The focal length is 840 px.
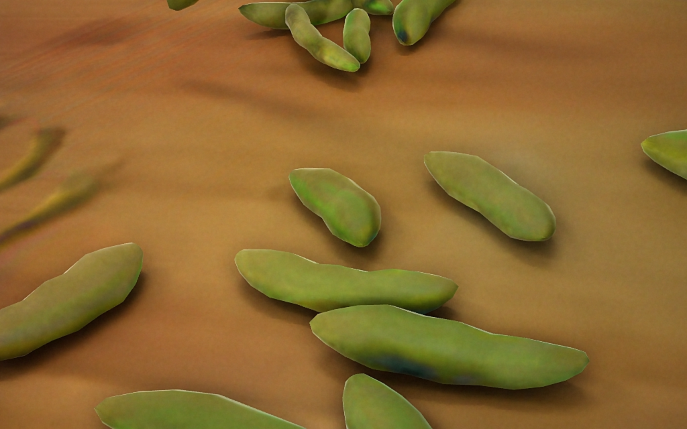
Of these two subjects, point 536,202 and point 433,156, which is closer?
point 536,202

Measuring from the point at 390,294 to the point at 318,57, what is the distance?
11.7 centimetres

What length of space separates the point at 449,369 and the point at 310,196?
6.2cm

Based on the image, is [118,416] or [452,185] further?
[452,185]

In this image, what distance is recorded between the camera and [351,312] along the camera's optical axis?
150 millimetres

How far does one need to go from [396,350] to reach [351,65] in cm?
12.0

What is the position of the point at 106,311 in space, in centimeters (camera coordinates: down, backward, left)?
(2.0, -17.2, 4.9)

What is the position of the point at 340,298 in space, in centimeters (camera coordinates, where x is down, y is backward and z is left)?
(1.6, -15.9, 0.1)

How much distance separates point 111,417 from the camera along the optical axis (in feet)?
0.460

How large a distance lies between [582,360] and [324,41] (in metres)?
0.146

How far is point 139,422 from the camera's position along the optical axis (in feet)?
0.451

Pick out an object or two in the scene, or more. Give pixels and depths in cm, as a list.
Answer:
- green pods (355, 42): 25.4 cm
- loose pod (68, 304): 16.6 cm

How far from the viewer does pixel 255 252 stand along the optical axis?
0.172 meters

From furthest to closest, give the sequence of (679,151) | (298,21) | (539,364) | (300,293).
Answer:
(298,21), (679,151), (300,293), (539,364)

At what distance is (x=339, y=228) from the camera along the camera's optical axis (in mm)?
178

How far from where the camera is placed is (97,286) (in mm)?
170

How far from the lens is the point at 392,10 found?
0.931 feet

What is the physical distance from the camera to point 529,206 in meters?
0.172
